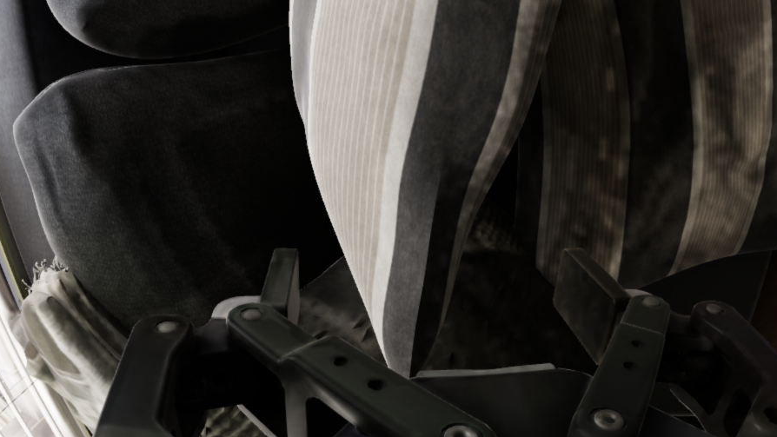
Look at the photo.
Q1. Is the light folded blanket at pixel (x=55, y=308) still farther away than 8.3 centimetres along the line the tool tip is pointing? Return a boolean.
A1. true

Q2. am I lined up on the spot at pixel (x=340, y=174) to within 1 centimetre
Return a boolean.
A2. false

Q3. Is the gripper going to be short of the spot at pixel (x=283, y=74) even after moving 70 centimetres in the direction it points? Return a boolean.
A3. false

Q4. Align with the light folded blanket at pixel (x=55, y=308): left or right?
A4. left

Q5. What's the along-axis gap between the gripper tips and the spot at pixel (x=340, y=174) (cm)?
A5. 11.3

Q6. Quick one: lateral offset from the jaws to the spot at pixel (x=283, y=74) (cm)? Count right as positive.
A6. -9.2

